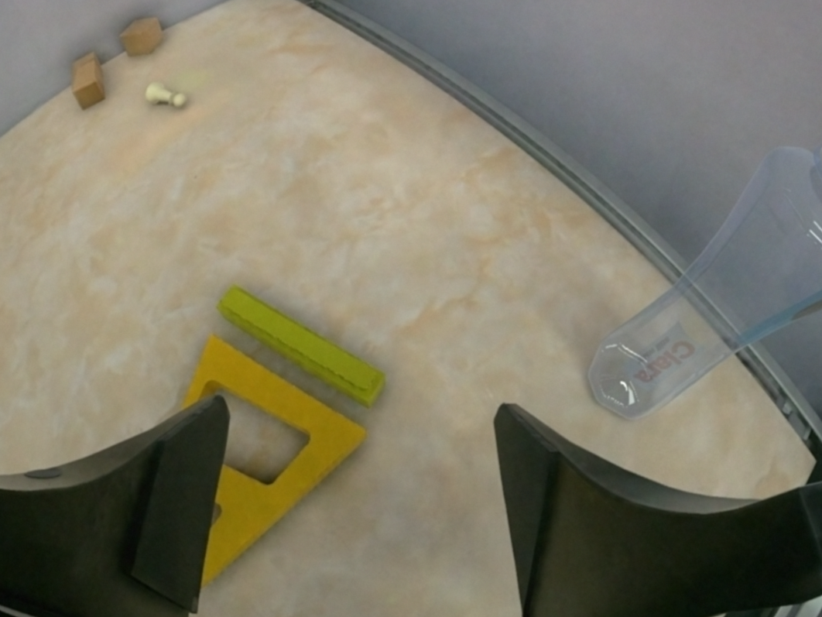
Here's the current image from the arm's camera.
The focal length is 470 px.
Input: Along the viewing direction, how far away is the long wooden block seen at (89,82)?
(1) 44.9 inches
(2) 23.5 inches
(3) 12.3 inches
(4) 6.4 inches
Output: 3
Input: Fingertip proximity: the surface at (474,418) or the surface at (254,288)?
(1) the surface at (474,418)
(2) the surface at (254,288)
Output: 1
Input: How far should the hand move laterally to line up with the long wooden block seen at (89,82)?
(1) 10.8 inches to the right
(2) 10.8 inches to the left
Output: 2
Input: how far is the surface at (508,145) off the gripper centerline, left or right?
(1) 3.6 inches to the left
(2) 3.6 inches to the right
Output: 2
